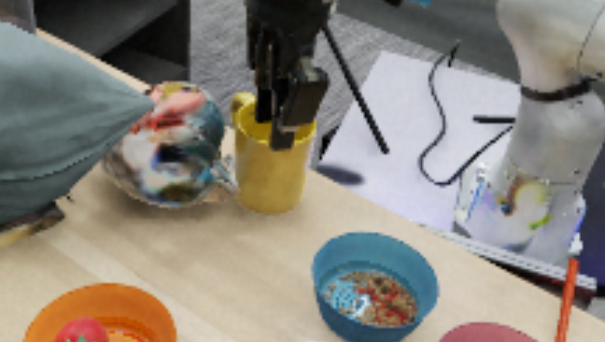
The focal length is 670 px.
Question: Work out how far the blue bowl located at x=345, y=248 is from the camera's viewpoint.
[A] 19 in
[B] 38 in
[C] 54 in
[D] 27 in
Answer: [D]

Question: So how far away from us is the orange bowl located at x=133, y=332 in this picture?
[A] 8 in
[B] 23 in
[C] 5 in
[D] 14 in
Answer: [B]

Question: Work out how much farther the surface at x=544, y=304 lies from the camera than the surface at x=320, y=85 does.
[A] 7 in
[B] 3 in
Answer: [A]

Question: The surface at x=533, y=23 nearer to the lens than the surface at x=177, y=96?
[A] No
[B] Yes
Answer: [A]

Question: Which one is closer up, the surface at x=427, y=183 or the surface at x=382, y=77?
[A] the surface at x=427, y=183
[B] the surface at x=382, y=77
Answer: [A]

Question: What's the depth of the surface at x=21, y=298 in this frame?
[A] 5 in
[B] 24 in
[C] 11 in
Answer: [B]

Question: dist the surface at x=21, y=298 to the orange bowl located at x=133, y=332?
[A] 4 in
[B] 1 in
[C] 2 in
Answer: [A]

